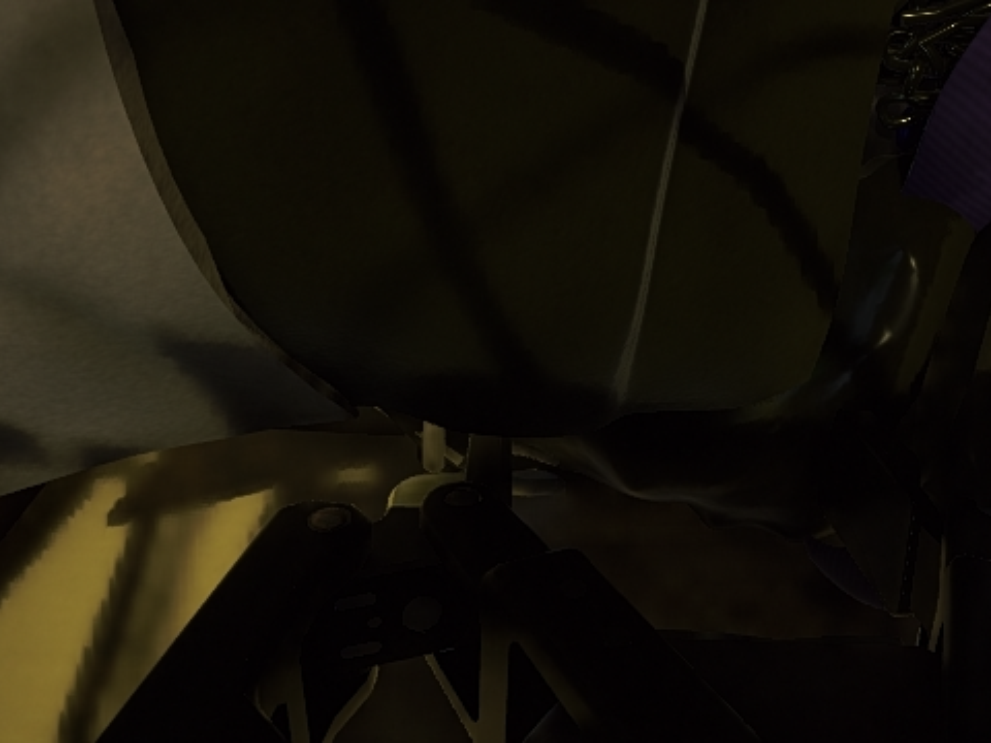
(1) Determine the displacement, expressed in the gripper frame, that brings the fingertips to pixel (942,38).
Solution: 47 millimetres right, 76 millimetres up and 8 millimetres forward to get there.
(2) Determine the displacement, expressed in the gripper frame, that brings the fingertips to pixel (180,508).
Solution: 104 millimetres left, 21 millimetres down and 10 millimetres forward to get there.
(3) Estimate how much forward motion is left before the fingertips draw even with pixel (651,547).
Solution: Estimated 6 millimetres.
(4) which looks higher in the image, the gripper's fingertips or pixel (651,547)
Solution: In the image, the gripper's fingertips appear higher than pixel (651,547).
